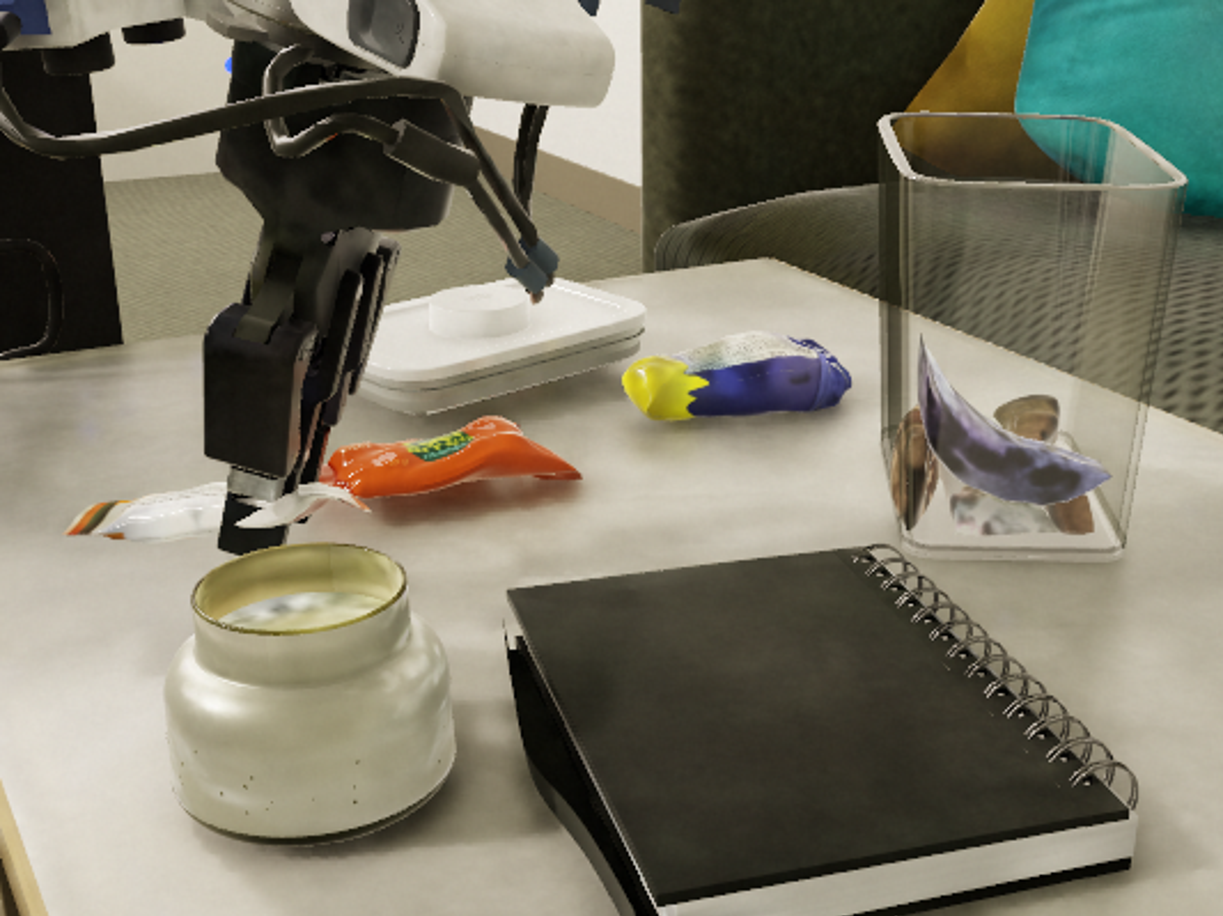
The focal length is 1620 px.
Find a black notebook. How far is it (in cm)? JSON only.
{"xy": [829, 701], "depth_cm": 48.3}
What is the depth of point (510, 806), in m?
0.466
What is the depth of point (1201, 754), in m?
0.499
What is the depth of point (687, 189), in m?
1.439
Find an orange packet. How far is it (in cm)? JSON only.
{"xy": [404, 460], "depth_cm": 66.1}
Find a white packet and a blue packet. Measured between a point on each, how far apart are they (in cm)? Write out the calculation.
White packet: at (150, 513), depth: about 55.6 cm
Blue packet: at (758, 382), depth: about 77.0 cm
Difference across the image: about 21.9 cm
Depth difference = 77.0 - 55.6 = 21.4 cm
Total distance = sqrt(difference across the image^2 + depth difference^2) = sqrt(21.9^2 + 21.4^2) = 30.6 cm
